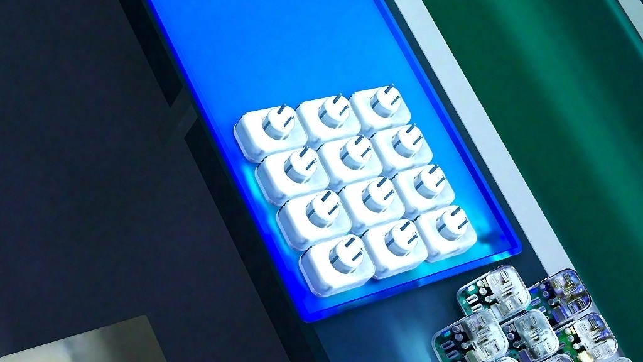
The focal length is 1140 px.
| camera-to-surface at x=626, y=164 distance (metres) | 1.72 |
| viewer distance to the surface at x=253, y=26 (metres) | 1.51 |
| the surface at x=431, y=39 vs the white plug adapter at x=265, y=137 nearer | white plug adapter at x=265, y=137 |
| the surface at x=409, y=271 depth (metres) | 1.41 |
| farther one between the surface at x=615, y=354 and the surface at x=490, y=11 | surface at x=490, y=11 |
